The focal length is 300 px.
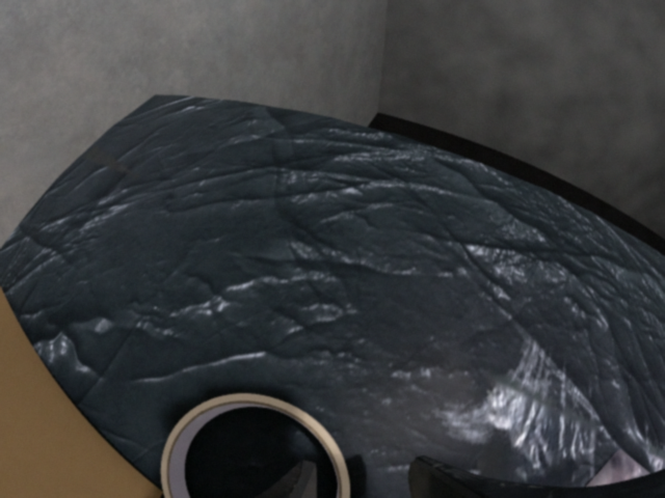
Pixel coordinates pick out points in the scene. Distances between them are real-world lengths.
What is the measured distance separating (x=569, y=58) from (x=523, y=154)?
1.976 feet

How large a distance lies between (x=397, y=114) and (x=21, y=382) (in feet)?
5.744

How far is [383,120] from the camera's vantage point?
152.9 cm

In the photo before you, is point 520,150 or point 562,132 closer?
point 562,132

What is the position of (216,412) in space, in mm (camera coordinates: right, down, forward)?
(-59, 83, 130)

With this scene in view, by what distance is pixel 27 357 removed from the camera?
122mm

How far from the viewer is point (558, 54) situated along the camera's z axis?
85.7 cm

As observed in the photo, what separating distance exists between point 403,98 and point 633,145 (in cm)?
129.6

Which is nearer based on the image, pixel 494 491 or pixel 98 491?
pixel 494 491

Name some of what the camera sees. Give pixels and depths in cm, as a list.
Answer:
- tape roll (177,478): 10.6 cm

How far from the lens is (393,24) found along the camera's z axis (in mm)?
1126

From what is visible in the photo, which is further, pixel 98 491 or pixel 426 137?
pixel 426 137

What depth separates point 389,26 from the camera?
45.01 inches

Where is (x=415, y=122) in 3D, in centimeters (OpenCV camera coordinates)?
(45.8, -70.1, 152.6)

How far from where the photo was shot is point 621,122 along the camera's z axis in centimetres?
88.1

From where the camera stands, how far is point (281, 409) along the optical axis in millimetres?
124

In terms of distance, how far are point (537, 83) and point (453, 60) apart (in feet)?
1.381

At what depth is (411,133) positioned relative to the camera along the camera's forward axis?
4.808ft
